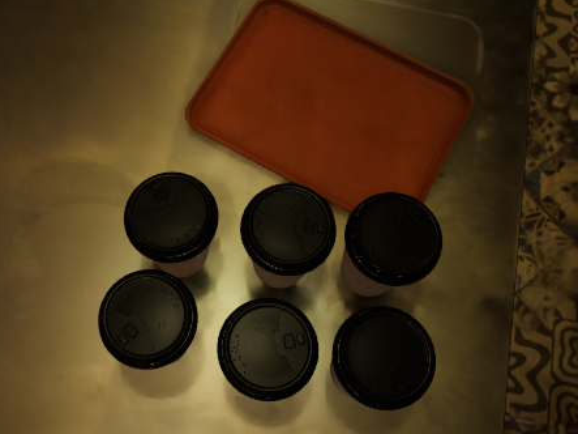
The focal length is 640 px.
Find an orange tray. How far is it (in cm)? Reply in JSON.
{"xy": [329, 97], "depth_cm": 80.5}
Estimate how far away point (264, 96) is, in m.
0.81
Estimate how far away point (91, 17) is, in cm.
85.1
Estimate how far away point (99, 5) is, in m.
0.86
